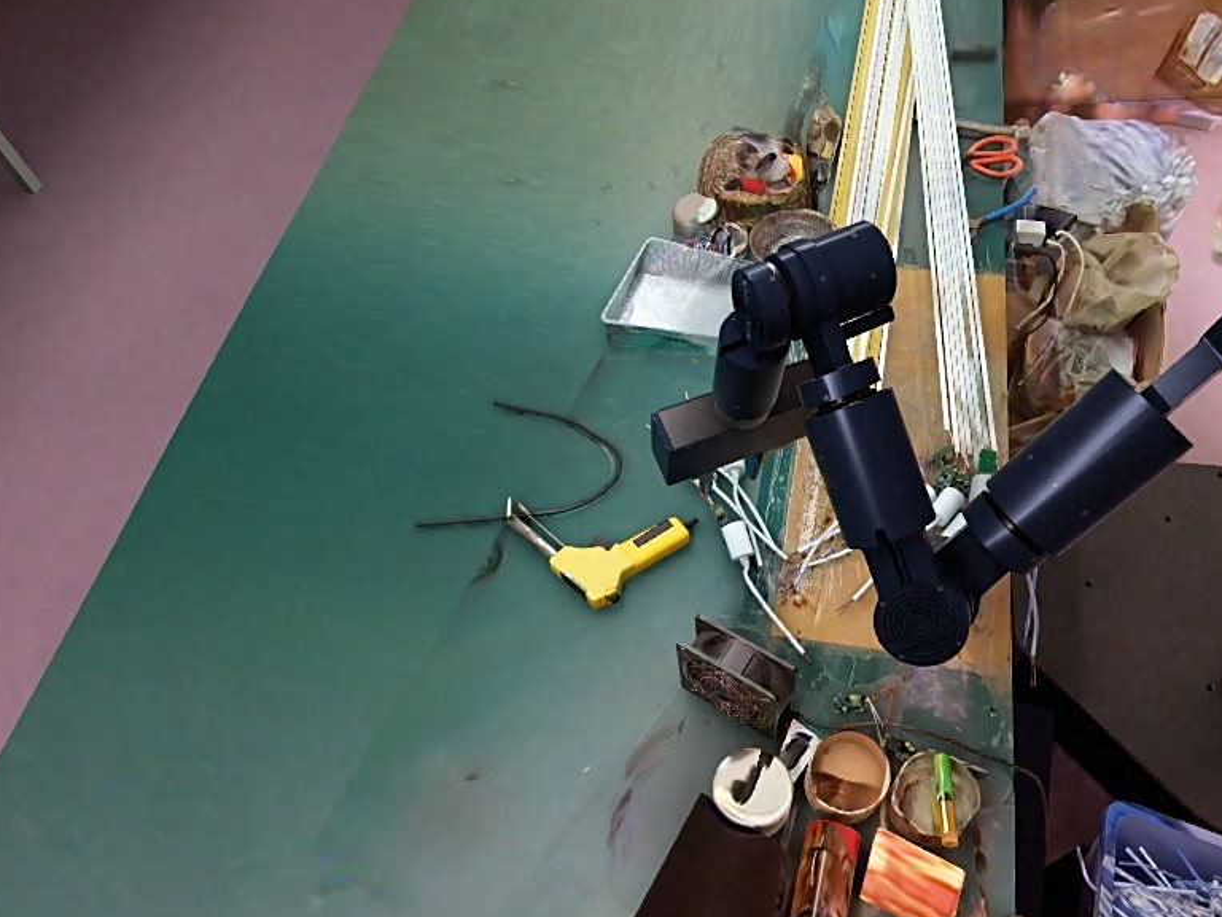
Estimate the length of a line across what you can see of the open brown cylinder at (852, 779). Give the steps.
Actual size ≈ 8.0 cm
Endpoints: (810, 758), (884, 795)
Size in the image = √((884 - 810)² + (795 - 758)²) = 83 px
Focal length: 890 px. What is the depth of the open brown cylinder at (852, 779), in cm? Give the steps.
Depth = focal length × actual size / size in the image = 890 × 8.0 / 83 = 85.8 cm
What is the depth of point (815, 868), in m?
0.833
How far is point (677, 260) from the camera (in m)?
1.274
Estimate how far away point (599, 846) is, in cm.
90.6
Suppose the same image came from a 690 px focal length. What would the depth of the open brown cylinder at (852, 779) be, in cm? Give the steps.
Depth = focal length × actual size / size in the image = 690 × 8.0 / 83 = 66.5 cm
